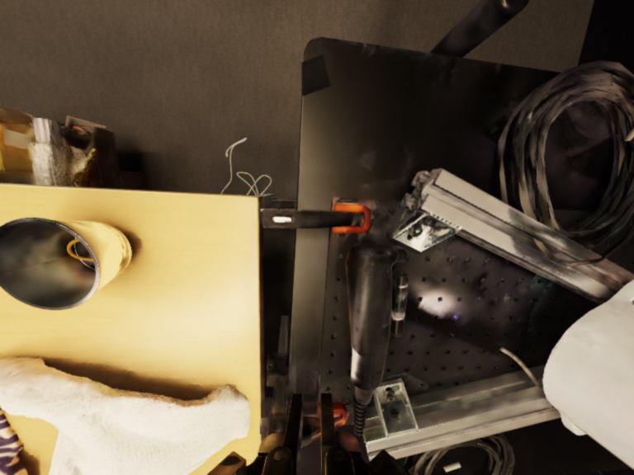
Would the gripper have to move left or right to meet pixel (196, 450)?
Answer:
left
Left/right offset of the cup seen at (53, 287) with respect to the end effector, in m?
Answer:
0.240 meters left
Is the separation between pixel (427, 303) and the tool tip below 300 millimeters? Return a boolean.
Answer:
true
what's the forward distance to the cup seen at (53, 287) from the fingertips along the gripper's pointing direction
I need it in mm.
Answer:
51 millimeters
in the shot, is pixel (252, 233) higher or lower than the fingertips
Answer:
higher
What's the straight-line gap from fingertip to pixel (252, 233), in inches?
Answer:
6.6 inches
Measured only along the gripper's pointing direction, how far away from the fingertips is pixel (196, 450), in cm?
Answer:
12.6 centimeters
